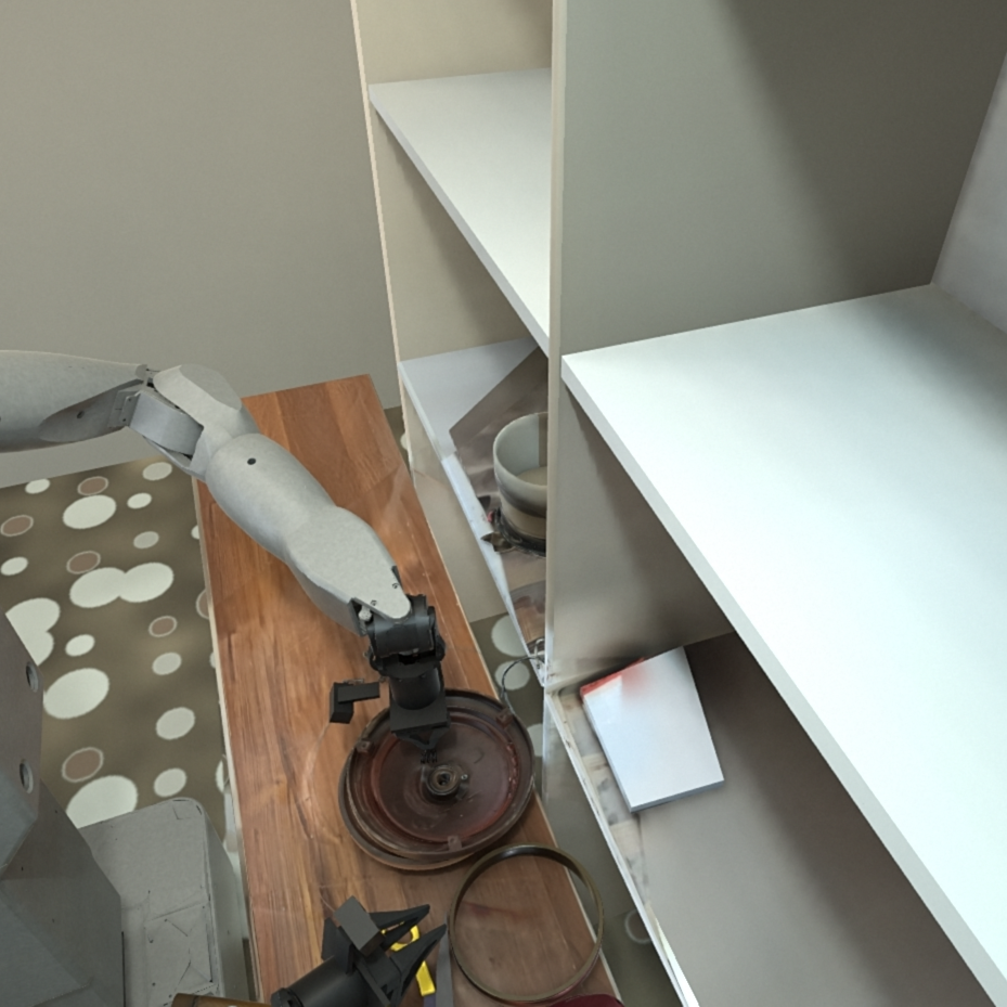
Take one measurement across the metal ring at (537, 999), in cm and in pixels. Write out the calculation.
Real size ≈ 17.9 cm
Edge pixels: (448, 924), (603, 924)
Size in pixels = 603 - 448 = 155 px
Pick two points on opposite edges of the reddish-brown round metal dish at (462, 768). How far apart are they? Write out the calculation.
Real size ≈ 23.4 cm
Edge pixels: (351, 805), (533, 746)
Size in pixels = √((533 - 351)² + (805 - 746)²) = 191 px
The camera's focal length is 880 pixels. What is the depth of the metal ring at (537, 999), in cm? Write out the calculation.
Distance = focal length × real size / size in pixels = 880 × 17.9 / 155 = 101.6 cm
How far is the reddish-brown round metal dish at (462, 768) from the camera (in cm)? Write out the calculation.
Distance = focal length × real size / size in pixels = 880 × 23.4 / 191 = 107.8 cm
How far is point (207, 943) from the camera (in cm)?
124.0
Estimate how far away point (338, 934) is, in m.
0.778
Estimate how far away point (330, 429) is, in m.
1.727
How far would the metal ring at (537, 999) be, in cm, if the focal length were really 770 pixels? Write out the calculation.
Distance = focal length × real size / size in pixels = 770 × 17.9 / 155 = 88.9 cm
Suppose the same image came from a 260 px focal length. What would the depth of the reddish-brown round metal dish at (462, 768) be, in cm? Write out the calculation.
Distance = focal length × real size / size in pixels = 260 × 23.4 / 191 = 31.9 cm
